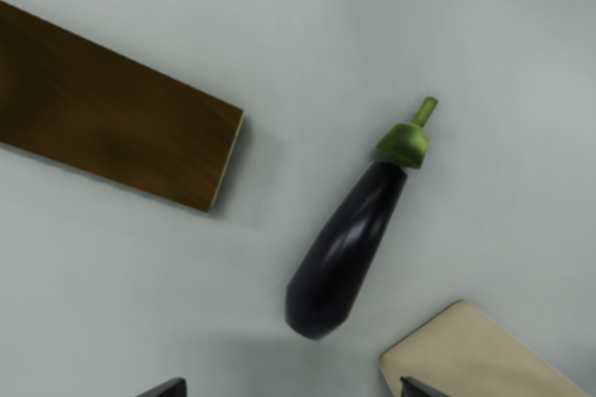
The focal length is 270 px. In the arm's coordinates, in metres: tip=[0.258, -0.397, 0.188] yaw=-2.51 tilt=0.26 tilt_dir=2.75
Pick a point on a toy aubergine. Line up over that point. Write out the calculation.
Toy aubergine: pixel (340, 243)
Spot straight below the gripper: (278, 275)
Offset right in the image ≈ 0.037 m
Offset up in the image ≈ 0.039 m
Image right, in the arm's axes = (cos(yaw), sin(yaw)) = (cos(-2.51), sin(-2.51)) = (-0.807, -0.590)
Image up, in the arm's axes = (-sin(yaw), cos(yaw)) = (0.590, -0.807)
Move = offset right * image right + offset up * image up = 0.037 * (-0.807, -0.590) + 0.039 * (0.590, -0.807) = (-0.007, -0.053) m
Target = tip + move = (0.258, -0.397) + (-0.007, -0.053) = (0.251, -0.450) m
Length of the move = sqrt((-0.007)^2 + (-0.053)^2) = 0.053 m
Lined up before moving (within 0.02 m)? 0.053 >= 0.02, so no
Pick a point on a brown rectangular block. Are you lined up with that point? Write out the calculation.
Brown rectangular block: pixel (53, 74)
Spot straight below the gripper: (278, 275)
Offset right in the image ≈ -0.108 m
Offset up in the image ≈ 0.130 m
Image right, in the arm's axes = (cos(yaw), sin(yaw)) = (cos(-2.51), sin(-2.51)) = (-0.807, -0.590)
Image up, in the arm's axes = (-sin(yaw), cos(yaw)) = (0.590, -0.807)
Move = offset right * image right + offset up * image up = -0.108 * (-0.807, -0.590) + 0.130 * (0.590, -0.807) = (0.164, -0.041) m
Target = tip + move = (0.258, -0.397) + (0.164, -0.041) = (0.422, -0.438) m
Length of the move = sqrt(0.164^2 + (-0.041)^2) = 0.169 m
Lined up (within 0.02 m)? 0.169 >= 0.02, so no
